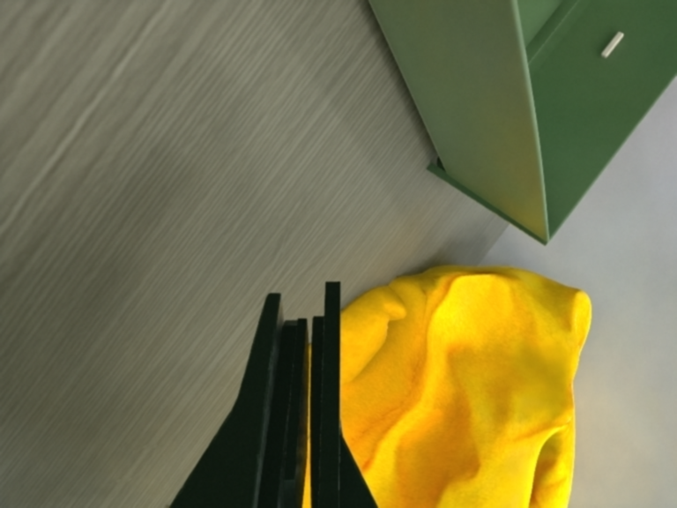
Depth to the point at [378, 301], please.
About 33.9 cm
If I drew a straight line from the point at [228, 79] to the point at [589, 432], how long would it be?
About 36.9 cm
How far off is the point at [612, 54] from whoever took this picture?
About 29.0 cm
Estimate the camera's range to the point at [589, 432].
About 43.2 cm
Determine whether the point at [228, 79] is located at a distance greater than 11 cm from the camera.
Yep
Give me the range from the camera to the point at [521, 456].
About 32.4 cm
